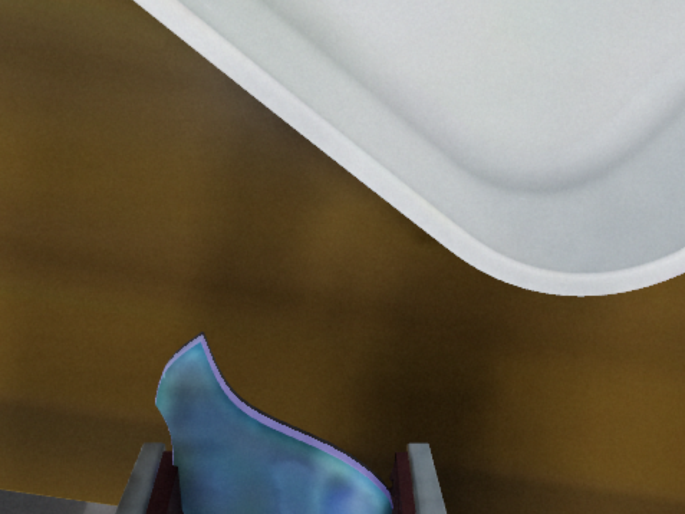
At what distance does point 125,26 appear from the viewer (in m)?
0.252

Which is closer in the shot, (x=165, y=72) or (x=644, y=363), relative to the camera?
(x=165, y=72)

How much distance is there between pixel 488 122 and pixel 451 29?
3.0 cm

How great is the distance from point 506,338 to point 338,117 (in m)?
0.124

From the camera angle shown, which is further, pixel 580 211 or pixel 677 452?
pixel 677 452

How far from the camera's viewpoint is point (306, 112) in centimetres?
19.6

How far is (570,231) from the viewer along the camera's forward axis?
0.776 feet

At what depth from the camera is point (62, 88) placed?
259 mm

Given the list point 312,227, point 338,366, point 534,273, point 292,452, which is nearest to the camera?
point 292,452

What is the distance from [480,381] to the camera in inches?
11.99

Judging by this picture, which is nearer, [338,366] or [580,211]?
[580,211]

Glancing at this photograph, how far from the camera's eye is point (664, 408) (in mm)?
310

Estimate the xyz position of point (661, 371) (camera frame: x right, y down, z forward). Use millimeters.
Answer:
(113, 40, 304)

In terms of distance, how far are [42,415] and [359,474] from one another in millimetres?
206

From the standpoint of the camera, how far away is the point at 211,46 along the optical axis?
19.0 centimetres

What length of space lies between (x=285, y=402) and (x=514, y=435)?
0.086m

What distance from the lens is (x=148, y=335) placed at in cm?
29.5

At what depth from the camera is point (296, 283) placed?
0.943 feet

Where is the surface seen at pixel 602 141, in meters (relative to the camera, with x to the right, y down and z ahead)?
(0.079, -0.035, 0.262)

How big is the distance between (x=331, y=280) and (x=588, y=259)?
9.4 centimetres

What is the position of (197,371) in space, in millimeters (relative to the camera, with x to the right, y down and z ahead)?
(-22, 17, 128)

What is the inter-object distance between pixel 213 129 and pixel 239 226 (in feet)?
0.107

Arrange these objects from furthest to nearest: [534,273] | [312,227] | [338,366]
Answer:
[338,366]
[312,227]
[534,273]
